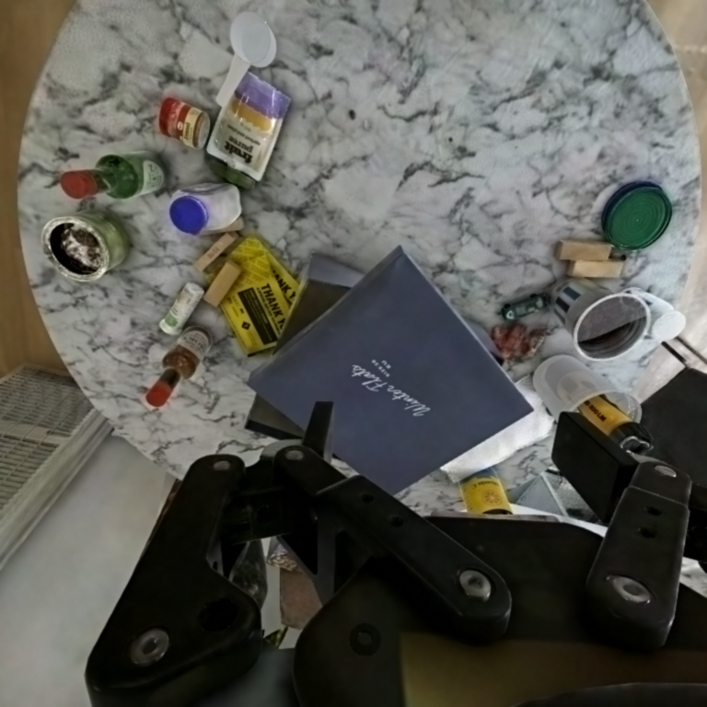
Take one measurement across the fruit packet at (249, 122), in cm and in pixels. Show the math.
Real span: about 11.1 cm
Opposite edges: (231, 168), (266, 82)
Apparent span = sqrt((266 - 231)^2 + (168 - 82)^2) = 93 px
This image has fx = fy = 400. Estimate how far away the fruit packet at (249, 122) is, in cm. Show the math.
Depth = focal length * real span / apparent span = 400 * 11.1 / 93 = 47.7 cm
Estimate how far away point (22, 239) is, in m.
0.597
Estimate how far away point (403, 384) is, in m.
0.558
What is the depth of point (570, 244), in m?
0.594
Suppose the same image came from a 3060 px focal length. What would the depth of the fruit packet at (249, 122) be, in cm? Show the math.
Depth = focal length * real span / apparent span = 3060 * 11.1 / 93 = 365.2 cm
